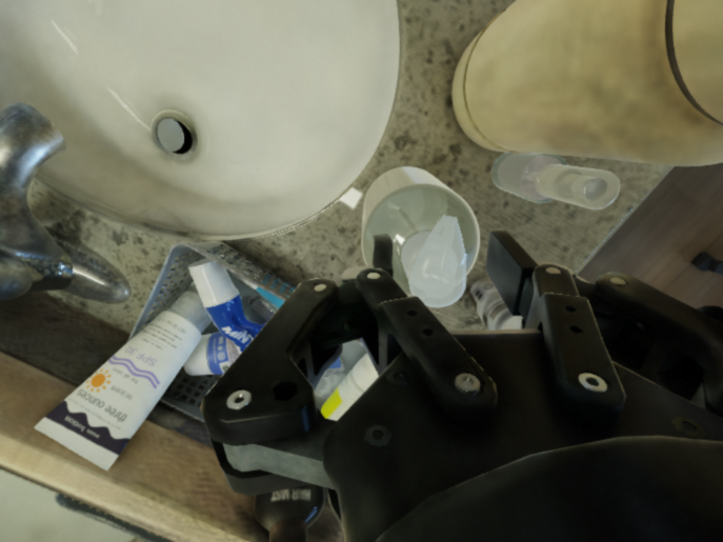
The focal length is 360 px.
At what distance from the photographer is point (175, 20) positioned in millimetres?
396

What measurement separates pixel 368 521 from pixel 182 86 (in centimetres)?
49.5

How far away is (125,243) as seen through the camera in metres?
0.340

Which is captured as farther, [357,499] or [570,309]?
[570,309]

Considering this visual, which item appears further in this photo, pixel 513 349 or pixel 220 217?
pixel 220 217

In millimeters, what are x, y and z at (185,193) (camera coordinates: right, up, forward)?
(-219, 97, 450)

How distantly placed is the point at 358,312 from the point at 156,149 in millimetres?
454

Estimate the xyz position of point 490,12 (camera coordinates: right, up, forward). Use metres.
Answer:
(0.097, 0.195, 0.268)

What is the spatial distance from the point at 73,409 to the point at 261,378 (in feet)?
0.918

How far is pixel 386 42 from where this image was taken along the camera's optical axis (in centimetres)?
32.2

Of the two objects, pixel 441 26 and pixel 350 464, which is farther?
pixel 441 26

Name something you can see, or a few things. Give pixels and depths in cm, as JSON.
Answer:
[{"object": "beige bottle", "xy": [600, 56], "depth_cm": 10.6}, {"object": "toiletry basket", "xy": [203, 249], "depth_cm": 29.0}]

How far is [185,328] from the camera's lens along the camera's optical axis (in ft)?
1.032

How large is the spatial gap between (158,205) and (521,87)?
0.380m

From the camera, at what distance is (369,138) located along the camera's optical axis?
1.167ft

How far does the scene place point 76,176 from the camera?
1.192 ft

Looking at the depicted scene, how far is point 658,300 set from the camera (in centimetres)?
10.7

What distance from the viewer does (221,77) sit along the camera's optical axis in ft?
1.363
